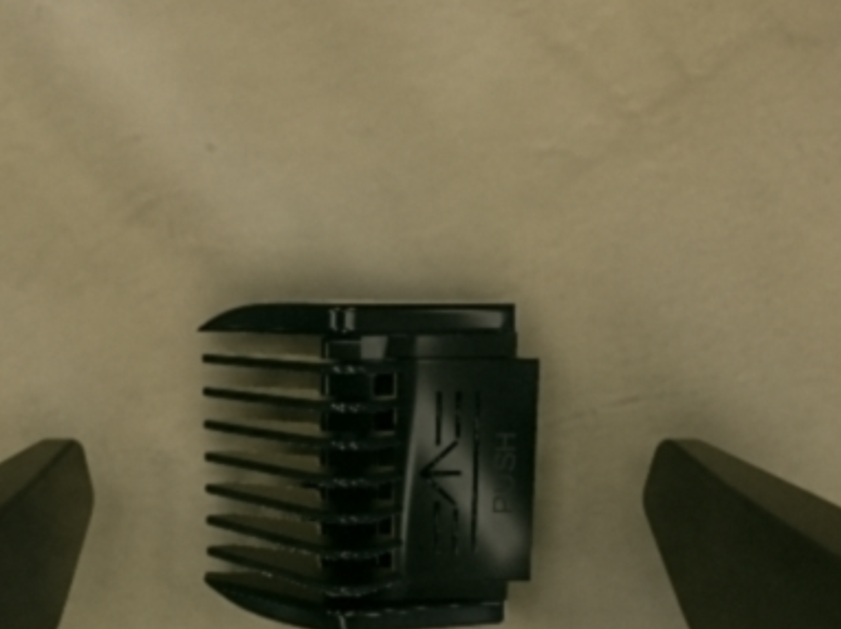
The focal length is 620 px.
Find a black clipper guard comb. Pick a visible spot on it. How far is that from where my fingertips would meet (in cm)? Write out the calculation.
Where the fingertips would meet: at (368, 474), depth ~ 7.7 cm
Black clipper guard comb: at (452, 493), depth ~ 8.6 cm
Ahead = object depth - fingertip depth = 8.6 - 7.7 = 0.9 cm
Right of the fingertips ~ 1.2 cm
Down from the fingertips ~ 0.4 cm
Total distance = sqrt(ahead**2 + right**2 + down**2) = sqrt(0.9**2 + 1.2**2 + 0.4**2) = 1.6 cm
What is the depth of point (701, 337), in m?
0.095
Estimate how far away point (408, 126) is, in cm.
9.1
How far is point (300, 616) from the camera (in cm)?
8.9
